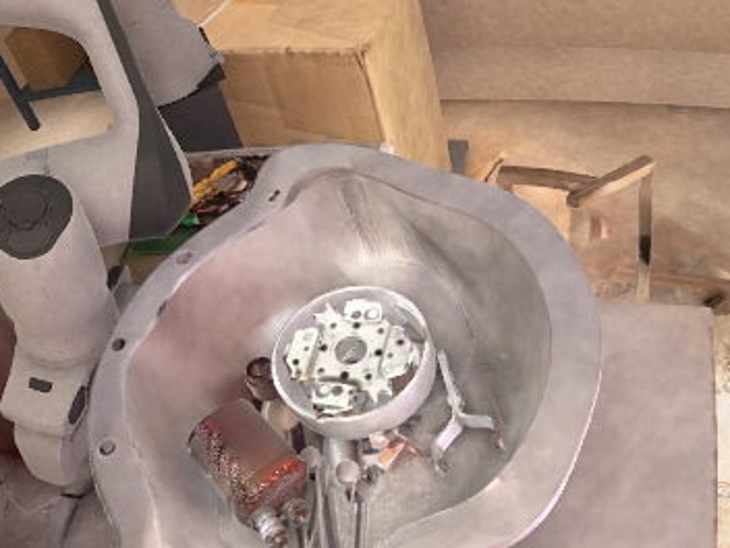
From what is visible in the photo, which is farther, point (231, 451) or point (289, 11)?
point (289, 11)

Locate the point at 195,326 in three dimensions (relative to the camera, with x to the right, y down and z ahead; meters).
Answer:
(-0.135, 0.041, 0.634)

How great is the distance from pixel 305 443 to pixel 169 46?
76.4 cm

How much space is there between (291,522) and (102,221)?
0.284 m

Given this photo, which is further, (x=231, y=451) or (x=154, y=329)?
(x=154, y=329)

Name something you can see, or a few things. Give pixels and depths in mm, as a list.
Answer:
- silver brush plate (390, 368): 580 mm
- reddish-brown solenoid (260, 457): 539 mm

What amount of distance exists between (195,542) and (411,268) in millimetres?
278

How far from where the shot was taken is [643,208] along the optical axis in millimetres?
1464

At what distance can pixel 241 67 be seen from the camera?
1675mm

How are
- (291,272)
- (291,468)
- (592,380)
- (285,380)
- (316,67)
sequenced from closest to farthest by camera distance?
1. (592,380)
2. (291,468)
3. (285,380)
4. (291,272)
5. (316,67)

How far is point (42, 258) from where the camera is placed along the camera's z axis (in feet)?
1.747

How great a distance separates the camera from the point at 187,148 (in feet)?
4.125

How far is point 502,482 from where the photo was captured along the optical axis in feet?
1.481

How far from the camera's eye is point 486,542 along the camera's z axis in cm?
42.9

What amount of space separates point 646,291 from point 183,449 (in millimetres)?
1266

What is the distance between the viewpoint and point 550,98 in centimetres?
240.7

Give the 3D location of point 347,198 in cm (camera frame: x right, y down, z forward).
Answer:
(-1.4, -6.3, 66.7)

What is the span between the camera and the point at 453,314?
2.098ft
